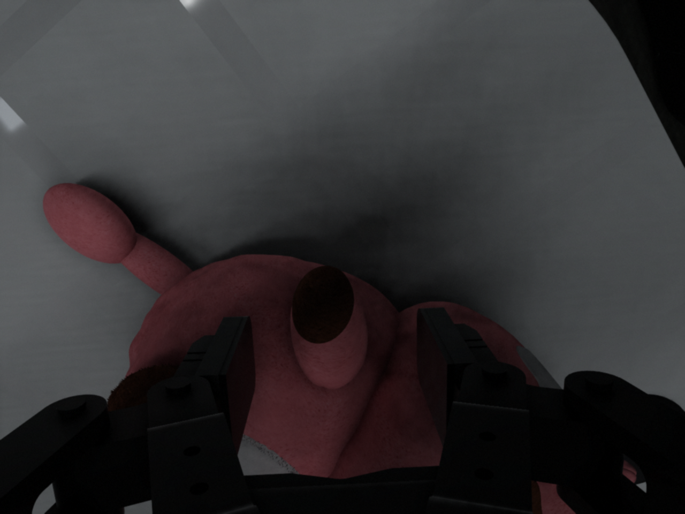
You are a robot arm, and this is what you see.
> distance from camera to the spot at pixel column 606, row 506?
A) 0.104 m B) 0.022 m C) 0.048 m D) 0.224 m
A
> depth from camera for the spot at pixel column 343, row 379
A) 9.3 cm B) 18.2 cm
B
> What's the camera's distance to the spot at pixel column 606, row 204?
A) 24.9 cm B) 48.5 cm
A
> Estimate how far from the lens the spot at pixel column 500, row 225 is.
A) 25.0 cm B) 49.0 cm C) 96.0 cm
A
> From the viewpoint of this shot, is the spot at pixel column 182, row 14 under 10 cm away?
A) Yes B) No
B
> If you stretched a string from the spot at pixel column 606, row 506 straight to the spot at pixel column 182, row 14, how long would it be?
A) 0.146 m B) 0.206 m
B
